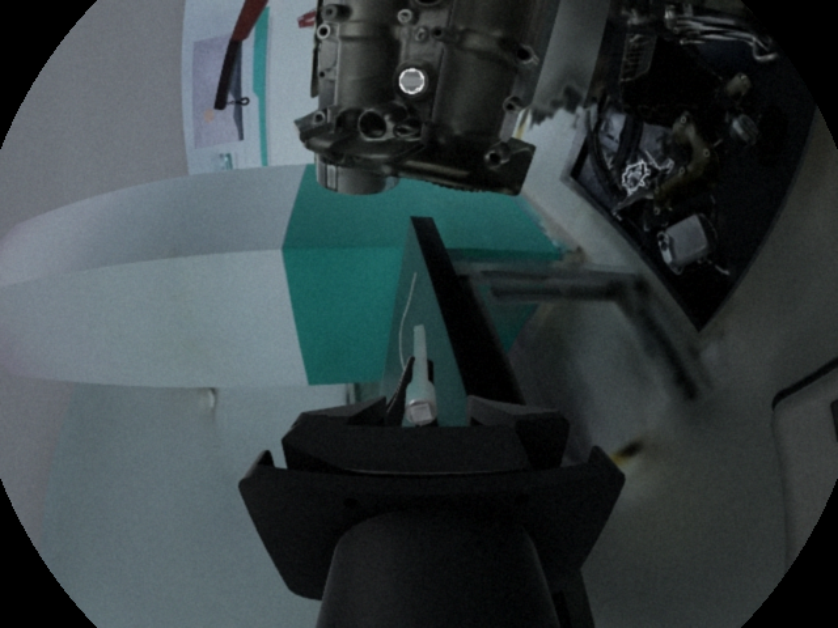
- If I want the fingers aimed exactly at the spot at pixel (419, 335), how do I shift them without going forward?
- 0.4 centimeters left and 1.2 centimeters up
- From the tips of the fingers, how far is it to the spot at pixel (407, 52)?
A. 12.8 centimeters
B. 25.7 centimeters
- B.
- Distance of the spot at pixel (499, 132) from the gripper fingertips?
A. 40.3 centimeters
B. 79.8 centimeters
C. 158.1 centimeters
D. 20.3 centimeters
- D.
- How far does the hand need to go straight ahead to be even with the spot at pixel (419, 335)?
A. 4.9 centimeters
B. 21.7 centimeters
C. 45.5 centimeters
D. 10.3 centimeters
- D.
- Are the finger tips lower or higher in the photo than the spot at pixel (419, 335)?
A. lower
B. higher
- A.
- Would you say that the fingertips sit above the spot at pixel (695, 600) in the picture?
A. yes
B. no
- A.
